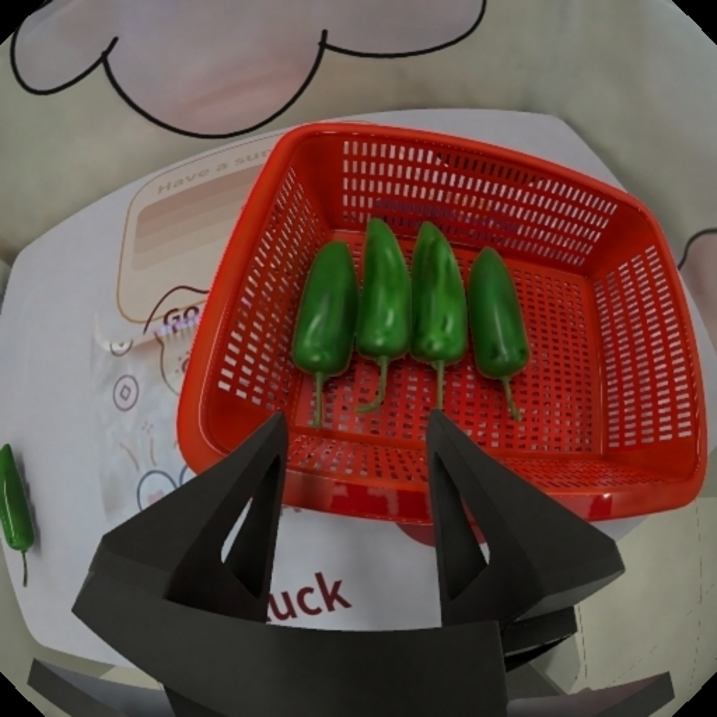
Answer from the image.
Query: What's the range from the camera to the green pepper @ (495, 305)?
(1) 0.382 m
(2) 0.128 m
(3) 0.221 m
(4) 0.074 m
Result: 3
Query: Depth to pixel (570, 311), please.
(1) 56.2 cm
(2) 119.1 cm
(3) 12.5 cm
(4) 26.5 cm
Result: 4
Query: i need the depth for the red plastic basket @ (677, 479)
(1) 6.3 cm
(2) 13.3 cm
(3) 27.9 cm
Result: 2
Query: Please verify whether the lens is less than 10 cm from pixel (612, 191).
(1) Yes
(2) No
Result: 2
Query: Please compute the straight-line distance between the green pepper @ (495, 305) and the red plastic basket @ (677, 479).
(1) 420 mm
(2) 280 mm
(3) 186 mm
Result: 3
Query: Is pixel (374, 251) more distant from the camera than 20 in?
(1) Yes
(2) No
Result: 2
